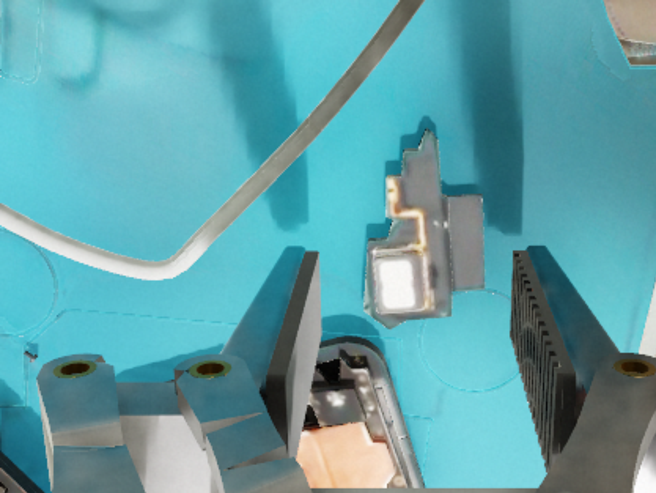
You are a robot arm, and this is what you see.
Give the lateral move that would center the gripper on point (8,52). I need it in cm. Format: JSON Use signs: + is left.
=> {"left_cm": 9.1}
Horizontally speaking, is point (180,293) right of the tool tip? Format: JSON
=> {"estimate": false}
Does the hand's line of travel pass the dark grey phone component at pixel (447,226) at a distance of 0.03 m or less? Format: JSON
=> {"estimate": true}
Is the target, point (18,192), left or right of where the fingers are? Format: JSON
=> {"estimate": "left"}
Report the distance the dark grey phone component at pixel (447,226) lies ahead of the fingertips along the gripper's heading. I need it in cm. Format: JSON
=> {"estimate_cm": 1.6}
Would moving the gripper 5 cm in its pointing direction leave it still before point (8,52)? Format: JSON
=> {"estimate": false}
